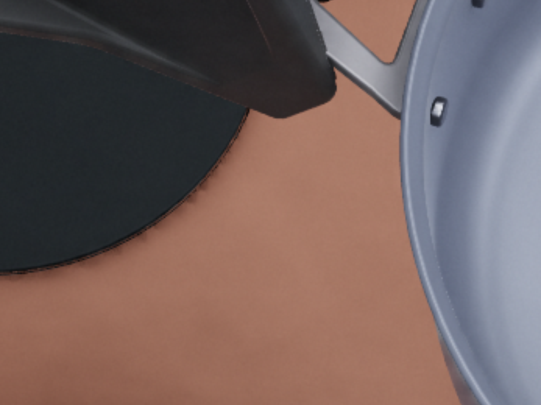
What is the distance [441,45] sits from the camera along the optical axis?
0.745 ft

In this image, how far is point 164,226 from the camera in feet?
1.225

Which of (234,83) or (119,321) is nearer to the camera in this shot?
(234,83)

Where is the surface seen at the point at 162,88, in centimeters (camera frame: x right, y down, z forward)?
(-2.1, -2.3, 38.2)

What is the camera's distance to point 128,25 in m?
0.225

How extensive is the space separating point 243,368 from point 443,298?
0.509 ft

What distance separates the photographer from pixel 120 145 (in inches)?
14.86

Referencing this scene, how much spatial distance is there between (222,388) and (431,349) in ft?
0.131

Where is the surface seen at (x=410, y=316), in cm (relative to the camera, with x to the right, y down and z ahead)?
(2.7, 2.2, 36.5)

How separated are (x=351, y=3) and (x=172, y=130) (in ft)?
0.152

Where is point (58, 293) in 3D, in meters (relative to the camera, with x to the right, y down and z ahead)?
(-0.040, 0.017, 0.368)

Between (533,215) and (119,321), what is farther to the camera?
(119,321)

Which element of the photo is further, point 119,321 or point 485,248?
point 119,321

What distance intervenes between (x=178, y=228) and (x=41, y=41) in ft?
0.159

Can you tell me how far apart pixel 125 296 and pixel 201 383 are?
0.90 inches

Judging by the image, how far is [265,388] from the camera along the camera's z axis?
0.360 meters

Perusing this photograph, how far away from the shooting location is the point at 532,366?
240 millimetres

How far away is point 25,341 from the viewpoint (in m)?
0.365

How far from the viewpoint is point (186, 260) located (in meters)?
0.370

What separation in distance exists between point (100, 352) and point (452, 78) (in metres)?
0.143

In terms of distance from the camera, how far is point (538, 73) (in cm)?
25.7
